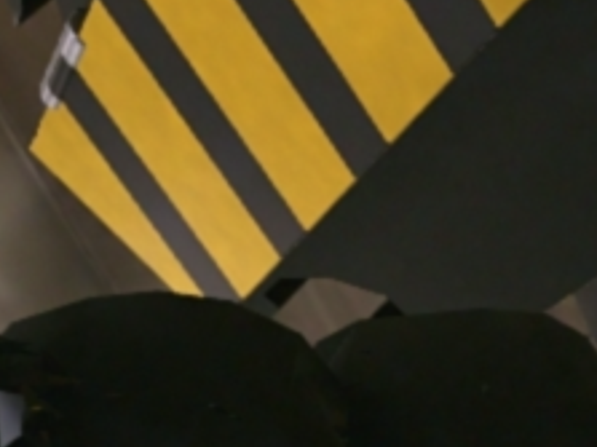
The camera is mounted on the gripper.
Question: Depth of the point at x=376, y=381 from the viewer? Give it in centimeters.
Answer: Measured from the camera, the point at x=376, y=381 is 7.7 cm away.

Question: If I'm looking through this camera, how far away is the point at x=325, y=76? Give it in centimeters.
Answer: The point at x=325, y=76 has a depth from the camera of 14.9 cm.

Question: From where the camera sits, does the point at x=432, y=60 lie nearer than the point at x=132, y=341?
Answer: No

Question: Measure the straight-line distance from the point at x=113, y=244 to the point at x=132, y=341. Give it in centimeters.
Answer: The point at x=132, y=341 lies at a distance from the point at x=113, y=244 of about 45.1 cm.

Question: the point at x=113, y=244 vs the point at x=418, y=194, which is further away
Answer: Between the point at x=113, y=244 and the point at x=418, y=194, the greater distance from the camera belongs to the point at x=113, y=244.

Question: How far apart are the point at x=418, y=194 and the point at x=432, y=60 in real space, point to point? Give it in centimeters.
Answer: The distance of the point at x=418, y=194 from the point at x=432, y=60 is about 3.1 cm.

